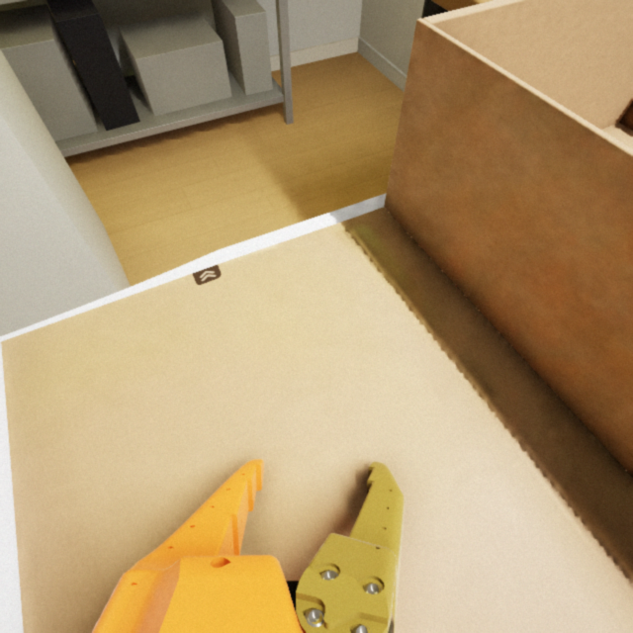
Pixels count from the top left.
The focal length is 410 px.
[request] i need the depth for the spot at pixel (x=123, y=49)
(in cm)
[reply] Roughly 155.6 cm.
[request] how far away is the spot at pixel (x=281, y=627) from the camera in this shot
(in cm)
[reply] Roughly 7.9 cm.
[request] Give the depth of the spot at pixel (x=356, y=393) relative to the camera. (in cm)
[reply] Approximately 18.9 cm.
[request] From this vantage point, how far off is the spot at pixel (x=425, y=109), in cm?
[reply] I'd estimate 19.1 cm.
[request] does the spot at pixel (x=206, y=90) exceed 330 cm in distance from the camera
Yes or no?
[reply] no
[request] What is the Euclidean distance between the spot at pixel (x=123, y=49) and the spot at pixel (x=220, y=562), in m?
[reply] Approximately 1.951 m.
